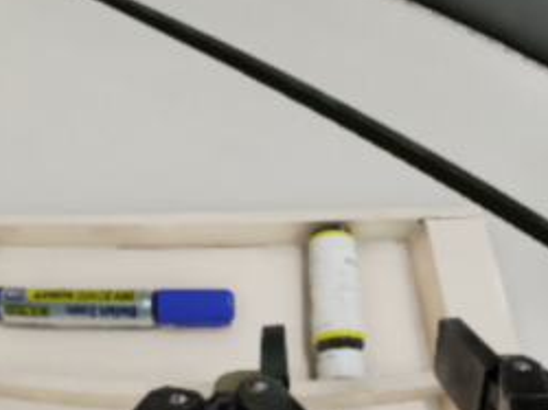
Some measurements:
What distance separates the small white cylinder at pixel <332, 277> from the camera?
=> 23.7cm
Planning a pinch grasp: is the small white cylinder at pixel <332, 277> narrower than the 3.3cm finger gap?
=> yes
